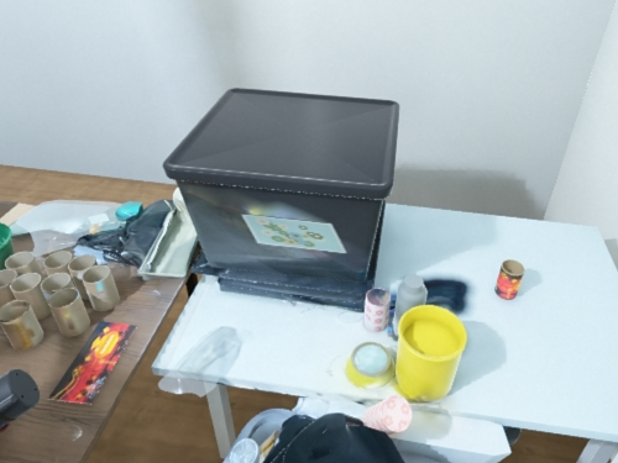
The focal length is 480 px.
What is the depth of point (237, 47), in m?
2.384
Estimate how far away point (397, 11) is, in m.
2.187
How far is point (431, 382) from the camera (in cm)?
101.4
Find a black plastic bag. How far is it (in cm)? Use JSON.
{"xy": [153, 217], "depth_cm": 137.7}
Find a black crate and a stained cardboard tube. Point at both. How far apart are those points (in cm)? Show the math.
Black crate: at (314, 200), depth ≈ 106.1 cm
Stained cardboard tube: at (17, 315), depth ≈ 107.9 cm
Difference in the image plane ≈ 72.0 cm
Depth difference = 107.9 - 106.1 = 1.8 cm
Distance = √(difference in the image plane² + depth difference²) = √(72.0² + 1.8²) = 72.0 cm
